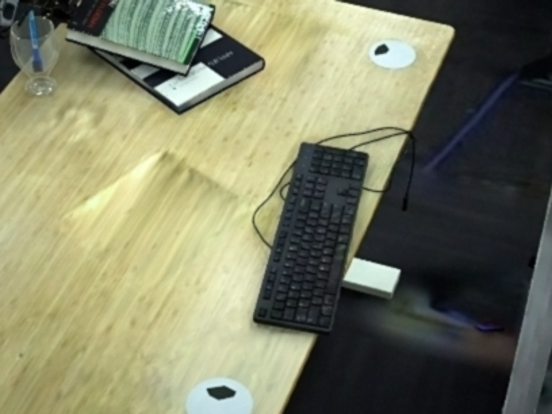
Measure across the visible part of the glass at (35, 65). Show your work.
True size ≈ 15.0 cm
Opposite edges: (35, 16), (35, 96)
Size in pixels = 96 − 16 = 80 px
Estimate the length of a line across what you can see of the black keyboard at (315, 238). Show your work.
True size ≈ 12.6 cm
Opposite edges: (276, 230), (349, 246)
Size in pixels = √((349 − 276)² + (246 − 230)²) = 75 px
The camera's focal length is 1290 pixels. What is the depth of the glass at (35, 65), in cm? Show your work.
Distance = focal length × true size ÷ size in pixels = 1290 × 15.0 ÷ 80 = 241.9 cm
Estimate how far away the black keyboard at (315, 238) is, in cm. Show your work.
Distance = focal length × true size ÷ size in pixels = 1290 × 12.6 ÷ 75 = 216.7 cm
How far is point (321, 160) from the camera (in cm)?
227.9
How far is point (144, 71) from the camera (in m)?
2.447
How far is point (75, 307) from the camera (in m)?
2.035
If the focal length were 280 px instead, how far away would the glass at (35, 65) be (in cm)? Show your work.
Distance = focal length × true size ÷ size in pixels = 280 × 15.0 ÷ 80 = 52.5 cm
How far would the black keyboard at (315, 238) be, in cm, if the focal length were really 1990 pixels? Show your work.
Distance = focal length × true size ÷ size in pixels = 1990 × 12.6 ÷ 75 = 334.3 cm
